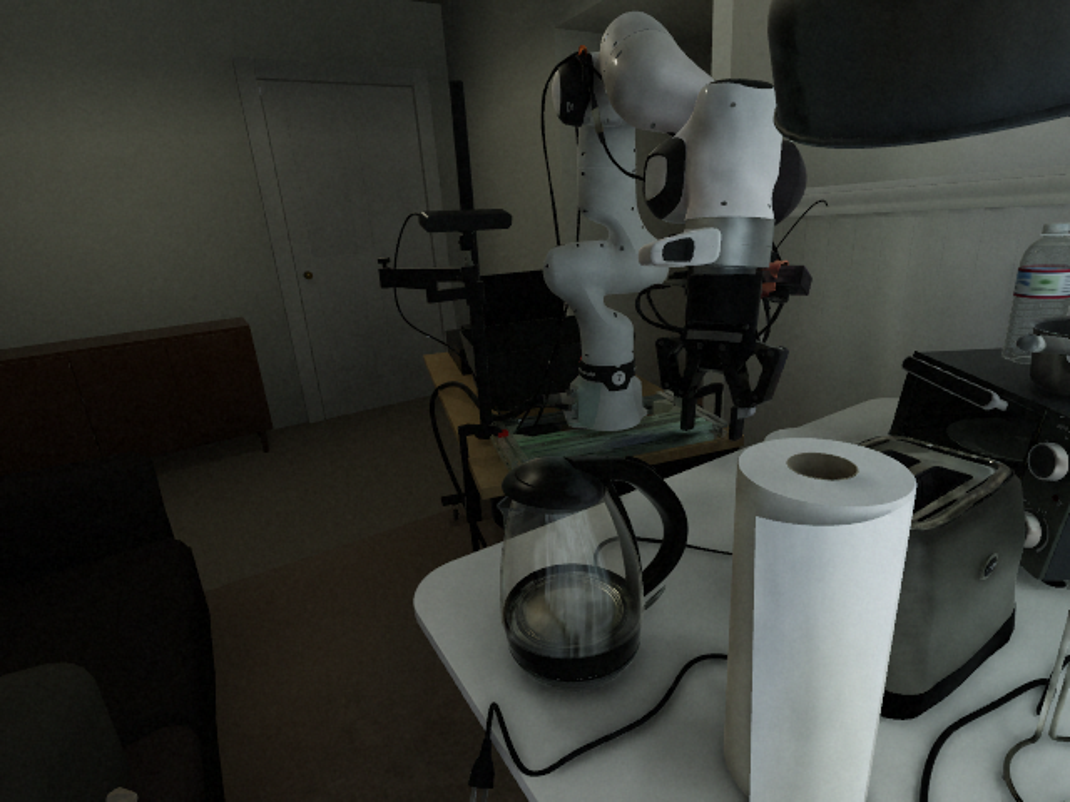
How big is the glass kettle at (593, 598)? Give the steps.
True size ≈ 21.5 cm
Endpoints: (591, 456), (595, 676)
Size in the image = √((595 - 591)² + (676 - 456)²) = 220 px
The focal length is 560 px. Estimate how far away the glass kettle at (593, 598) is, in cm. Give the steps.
Depth = focal length × true size / size in the image = 560 × 21.5 / 220 = 54.7 cm
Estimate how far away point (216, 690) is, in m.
1.573
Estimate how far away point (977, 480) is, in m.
0.556
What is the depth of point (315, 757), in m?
1.351
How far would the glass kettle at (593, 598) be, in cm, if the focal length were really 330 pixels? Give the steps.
Depth = focal length × true size / size in the image = 330 × 21.5 / 220 = 32.2 cm
